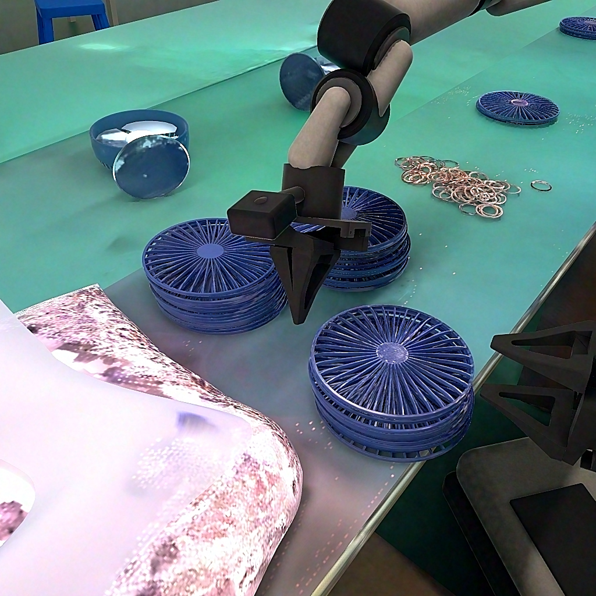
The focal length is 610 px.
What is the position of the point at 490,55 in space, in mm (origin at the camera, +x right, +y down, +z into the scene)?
(445, -561, 1413)

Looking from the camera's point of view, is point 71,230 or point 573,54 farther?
point 573,54

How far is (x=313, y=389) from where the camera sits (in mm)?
536

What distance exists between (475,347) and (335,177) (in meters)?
0.24

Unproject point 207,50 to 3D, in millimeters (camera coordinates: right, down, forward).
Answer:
(-205, -562, 1385)

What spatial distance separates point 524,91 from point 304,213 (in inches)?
35.25

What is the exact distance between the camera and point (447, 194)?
0.89 metres

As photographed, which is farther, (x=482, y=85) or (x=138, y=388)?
(x=482, y=85)

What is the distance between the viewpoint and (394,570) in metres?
0.79

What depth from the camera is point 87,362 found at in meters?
0.51

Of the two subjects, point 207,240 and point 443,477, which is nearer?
point 207,240

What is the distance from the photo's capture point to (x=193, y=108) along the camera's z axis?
1120 mm

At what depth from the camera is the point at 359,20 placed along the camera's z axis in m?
0.49

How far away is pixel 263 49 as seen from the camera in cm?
140.2

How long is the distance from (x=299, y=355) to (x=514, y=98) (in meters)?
0.82

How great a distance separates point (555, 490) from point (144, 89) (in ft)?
3.51

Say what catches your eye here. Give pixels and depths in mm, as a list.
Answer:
- blue round fixture (135, 154): 792 mm
- fan grille (354, 212): 725 mm

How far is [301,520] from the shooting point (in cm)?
47.2
